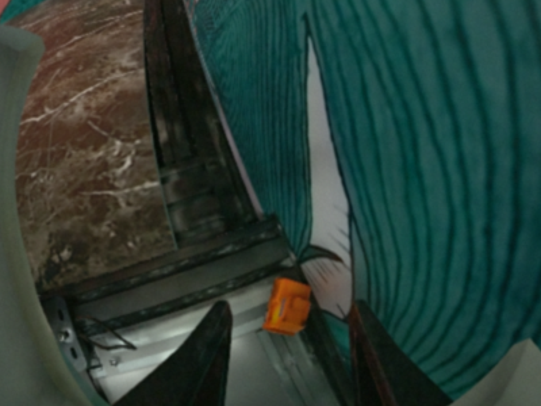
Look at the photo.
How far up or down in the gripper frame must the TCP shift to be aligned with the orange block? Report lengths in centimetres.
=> Should be 7.3cm down.
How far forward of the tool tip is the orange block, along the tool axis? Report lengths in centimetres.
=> 4.5cm in the pointing direction.
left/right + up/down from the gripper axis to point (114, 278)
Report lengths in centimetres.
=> Aligning the claw with point (114, 278) in the gripper frame takes 15.3cm to the left and 5.5cm down.
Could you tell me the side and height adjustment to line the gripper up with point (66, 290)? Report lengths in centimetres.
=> 20.4cm to the left and 5.8cm down to line up with point (66, 290).
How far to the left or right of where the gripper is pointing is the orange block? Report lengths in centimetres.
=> Something like 0.8cm to the left.
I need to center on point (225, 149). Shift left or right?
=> left
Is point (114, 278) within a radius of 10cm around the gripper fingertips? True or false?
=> false
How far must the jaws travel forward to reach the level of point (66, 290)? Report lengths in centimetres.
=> Point (66, 290) is 2.9cm ahead.
